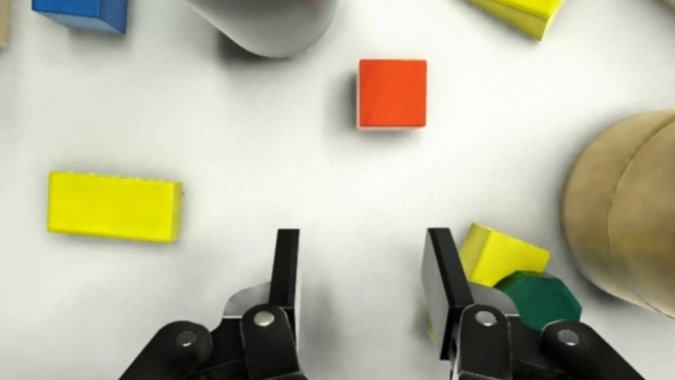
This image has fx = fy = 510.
Q: How far is the spot at pixel (x=524, y=14) to the red block near (x=398, y=99)?
A. 15 centimeters
B. 3 centimeters
C. 7 centimeters
D. 33 centimeters
A: C. 7 centimeters
Q: Tell me the distance from the camera to the spot at pixel (x=197, y=156).
A. 25 centimeters
B. 17 centimeters
A: A. 25 centimeters
Q: Find the distance between the red block near (x=398, y=99) and the camera.
A. 22 centimeters
B. 6 centimeters
C. 3 centimeters
D. 11 centimeters
A: A. 22 centimeters
